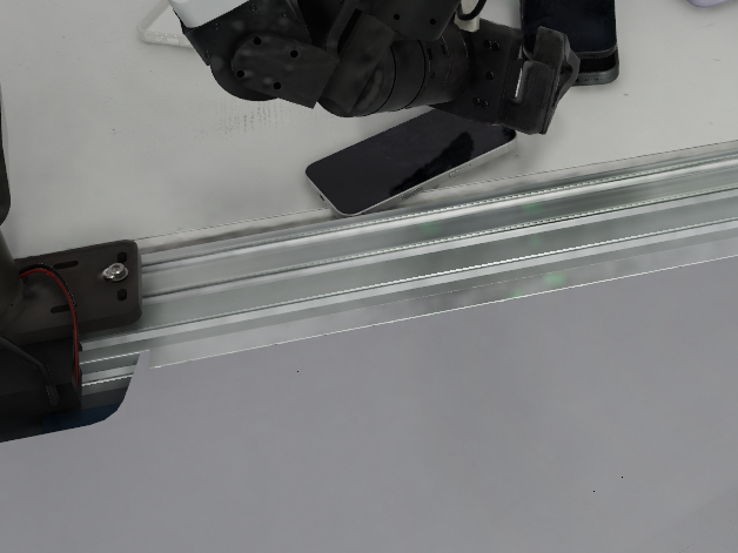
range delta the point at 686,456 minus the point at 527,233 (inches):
-6.3
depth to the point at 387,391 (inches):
30.2
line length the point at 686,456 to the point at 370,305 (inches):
8.9
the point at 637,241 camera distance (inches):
33.2
